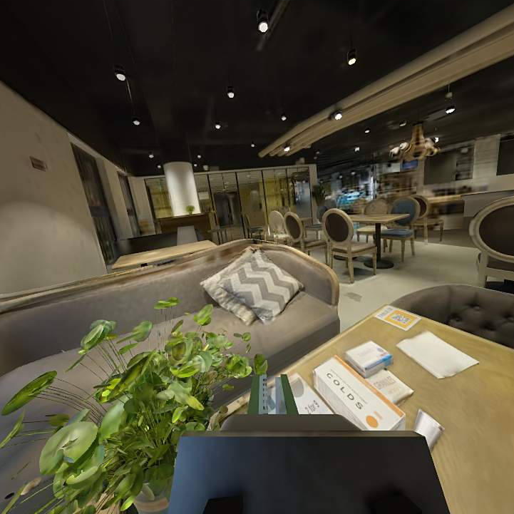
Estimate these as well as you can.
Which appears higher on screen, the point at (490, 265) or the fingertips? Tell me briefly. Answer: In the photo, the point at (490, 265) appears higher than the fingertips.
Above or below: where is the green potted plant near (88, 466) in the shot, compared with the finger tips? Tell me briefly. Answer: The green potted plant near (88, 466) appears below the finger tips in the shot.
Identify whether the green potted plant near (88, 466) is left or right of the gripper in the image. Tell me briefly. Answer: The green potted plant near (88, 466)? left.
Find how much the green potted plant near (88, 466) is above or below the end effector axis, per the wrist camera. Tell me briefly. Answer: Move 4.6 inches down.
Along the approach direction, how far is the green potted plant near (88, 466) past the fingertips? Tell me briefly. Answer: 3.6 inches or so.
